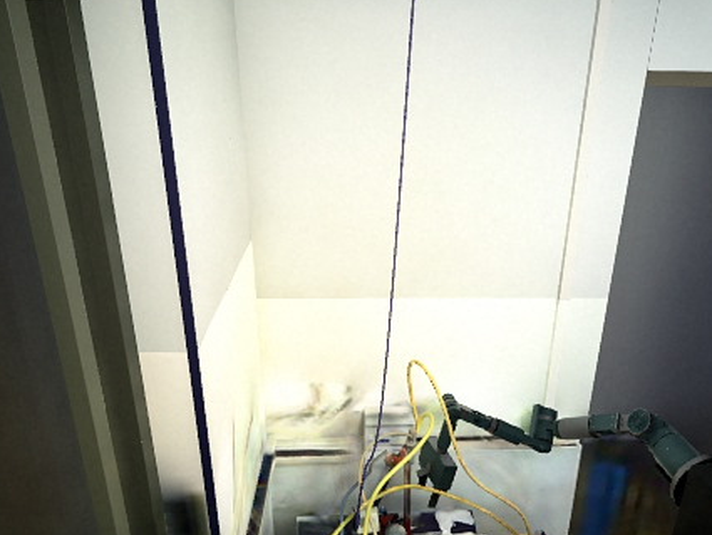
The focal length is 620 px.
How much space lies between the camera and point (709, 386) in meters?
2.22

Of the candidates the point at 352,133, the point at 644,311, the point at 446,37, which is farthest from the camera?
the point at 644,311

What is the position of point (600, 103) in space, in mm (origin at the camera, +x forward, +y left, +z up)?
(1710, -693, 466)

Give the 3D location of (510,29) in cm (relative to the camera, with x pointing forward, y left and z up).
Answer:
(163.9, -41.6, 64.2)

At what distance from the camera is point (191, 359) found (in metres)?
1.28

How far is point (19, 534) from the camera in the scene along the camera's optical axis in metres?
0.91

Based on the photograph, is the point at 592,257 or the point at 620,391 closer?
the point at 592,257

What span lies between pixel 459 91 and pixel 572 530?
1.86 m

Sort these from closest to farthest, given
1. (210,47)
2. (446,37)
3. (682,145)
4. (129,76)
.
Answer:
1. (129,76)
2. (210,47)
3. (446,37)
4. (682,145)

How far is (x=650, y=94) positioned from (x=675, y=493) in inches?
44.60

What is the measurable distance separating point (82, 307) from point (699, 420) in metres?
2.21

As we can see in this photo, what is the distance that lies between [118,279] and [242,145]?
2.236 feet

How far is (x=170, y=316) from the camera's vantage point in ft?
4.08

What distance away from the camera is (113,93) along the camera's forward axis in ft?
3.53

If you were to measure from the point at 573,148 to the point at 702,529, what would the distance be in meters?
1.03

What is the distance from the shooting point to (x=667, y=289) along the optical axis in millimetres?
2066

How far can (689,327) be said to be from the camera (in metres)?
2.12

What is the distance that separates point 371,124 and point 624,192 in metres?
0.79

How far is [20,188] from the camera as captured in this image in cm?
91.0

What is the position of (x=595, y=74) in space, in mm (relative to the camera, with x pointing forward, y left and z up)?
(1656, -657, 529)

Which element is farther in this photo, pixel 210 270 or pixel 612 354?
pixel 612 354

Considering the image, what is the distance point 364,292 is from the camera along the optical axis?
1.95 meters

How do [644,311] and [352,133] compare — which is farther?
[644,311]
